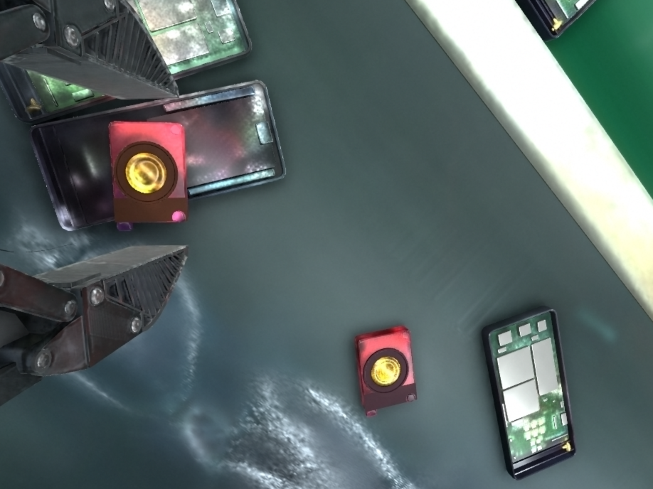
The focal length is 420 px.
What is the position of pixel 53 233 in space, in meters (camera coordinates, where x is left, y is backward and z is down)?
(0.135, -0.204, -0.005)

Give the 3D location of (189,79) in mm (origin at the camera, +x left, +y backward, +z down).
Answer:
(69, -209, -82)

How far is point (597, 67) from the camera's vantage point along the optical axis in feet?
0.901

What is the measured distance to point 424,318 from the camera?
0.262m

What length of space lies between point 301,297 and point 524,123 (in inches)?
6.63

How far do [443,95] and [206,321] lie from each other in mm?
183

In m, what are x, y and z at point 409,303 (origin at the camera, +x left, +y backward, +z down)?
(-0.050, -0.258, 0.036)

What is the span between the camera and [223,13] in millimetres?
200

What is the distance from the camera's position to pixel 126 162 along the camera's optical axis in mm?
193

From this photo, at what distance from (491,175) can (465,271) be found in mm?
60

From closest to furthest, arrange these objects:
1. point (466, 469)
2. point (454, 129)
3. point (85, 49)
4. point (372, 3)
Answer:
point (85, 49) < point (372, 3) < point (454, 129) < point (466, 469)

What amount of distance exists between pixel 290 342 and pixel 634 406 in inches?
10.26

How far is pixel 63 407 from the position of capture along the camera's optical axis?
0.717 ft

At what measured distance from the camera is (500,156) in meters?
0.257

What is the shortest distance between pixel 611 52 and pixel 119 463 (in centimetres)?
38.6

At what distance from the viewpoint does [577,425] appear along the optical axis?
11.98 inches

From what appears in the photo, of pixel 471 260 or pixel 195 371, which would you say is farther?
pixel 471 260

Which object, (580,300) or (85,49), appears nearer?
(85,49)

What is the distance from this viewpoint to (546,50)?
0.252m

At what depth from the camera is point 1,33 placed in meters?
0.088

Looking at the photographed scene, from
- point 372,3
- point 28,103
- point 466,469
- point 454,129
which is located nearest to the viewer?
point 28,103

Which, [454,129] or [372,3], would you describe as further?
[454,129]

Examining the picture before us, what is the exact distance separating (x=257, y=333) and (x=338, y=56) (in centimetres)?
15.8
